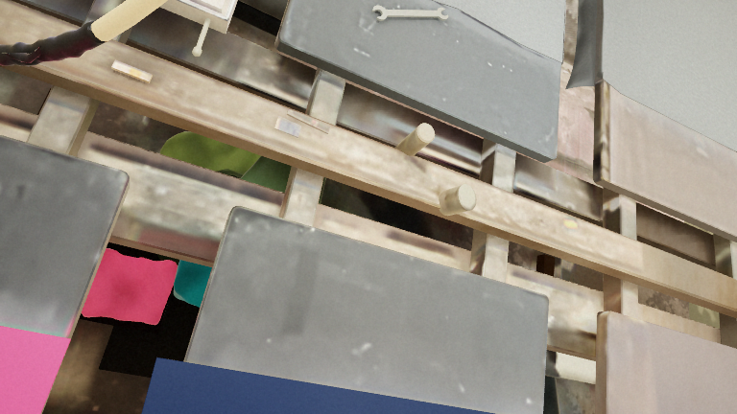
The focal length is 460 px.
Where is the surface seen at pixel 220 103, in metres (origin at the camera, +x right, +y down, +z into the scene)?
(-0.147, -0.102, 0.458)

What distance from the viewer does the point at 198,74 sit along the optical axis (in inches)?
17.93

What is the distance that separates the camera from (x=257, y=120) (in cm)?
47.0

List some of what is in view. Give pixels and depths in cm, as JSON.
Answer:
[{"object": "long brown beam", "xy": [616, 252], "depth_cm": 63.7}, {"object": "small wrench", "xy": [392, 11], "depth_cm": 58.9}, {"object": "short beige cylinder", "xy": [448, 202], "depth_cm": 52.2}, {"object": "pale grey scrap", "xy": [292, 130], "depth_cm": 48.0}]

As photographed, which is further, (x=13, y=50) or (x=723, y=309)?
(x=723, y=309)

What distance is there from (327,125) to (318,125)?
13 millimetres

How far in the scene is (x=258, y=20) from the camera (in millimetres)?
1424

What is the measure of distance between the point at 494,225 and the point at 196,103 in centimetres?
36.4

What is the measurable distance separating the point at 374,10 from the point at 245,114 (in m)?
0.23

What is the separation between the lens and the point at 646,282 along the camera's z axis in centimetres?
66.1

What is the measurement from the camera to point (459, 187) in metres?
0.51

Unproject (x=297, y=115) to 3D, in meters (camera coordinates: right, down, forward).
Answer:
(-0.075, -0.097, 0.486)

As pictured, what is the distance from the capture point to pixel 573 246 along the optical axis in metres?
0.61

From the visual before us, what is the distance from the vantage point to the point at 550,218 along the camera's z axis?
23.72 inches

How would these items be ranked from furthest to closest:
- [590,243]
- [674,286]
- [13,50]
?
[674,286] > [590,243] > [13,50]

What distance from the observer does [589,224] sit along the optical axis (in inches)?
24.76

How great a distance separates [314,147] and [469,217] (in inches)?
8.04

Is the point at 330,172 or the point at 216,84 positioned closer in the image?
the point at 216,84
